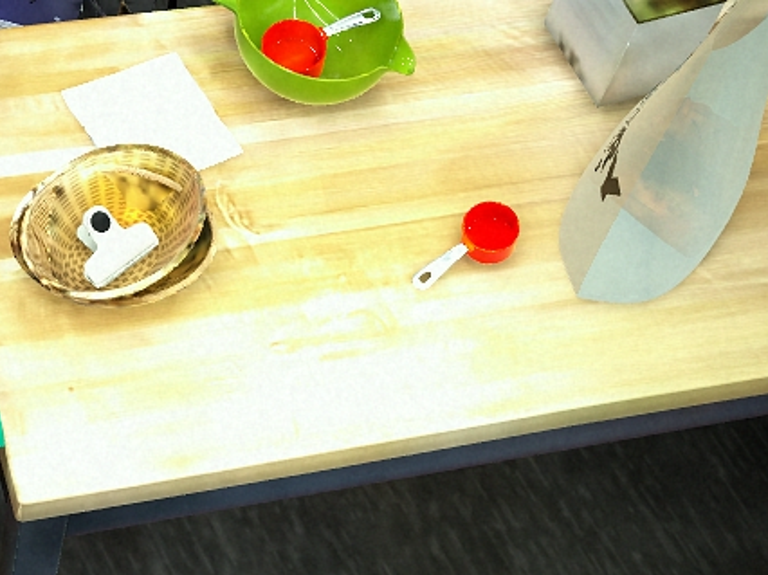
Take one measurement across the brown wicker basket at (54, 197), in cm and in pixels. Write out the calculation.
Actual size ≈ 20.9 cm
Opposite edges: (27, 264), (201, 177)
Size in the image = √((201 − 27)² + (264 − 177)²) = 195 px
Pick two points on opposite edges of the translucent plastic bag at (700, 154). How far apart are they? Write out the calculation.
Actual size ≈ 15.2 cm
Opposite edges: (632, 109), (746, 185)
Size in the image = √((746 − 632)² + (185 − 109)²) = 137 px
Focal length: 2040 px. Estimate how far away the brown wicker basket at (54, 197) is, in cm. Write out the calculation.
Distance from the camera = focal length × actual size ÷ size in the image = 2040 × 20.9 ÷ 195 = 218.6 cm
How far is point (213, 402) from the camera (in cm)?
207.9
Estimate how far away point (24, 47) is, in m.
2.29
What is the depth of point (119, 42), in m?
2.31
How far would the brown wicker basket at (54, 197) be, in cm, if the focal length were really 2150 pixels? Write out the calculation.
Distance from the camera = focal length × actual size ÷ size in the image = 2150 × 20.9 ÷ 195 = 230.4 cm
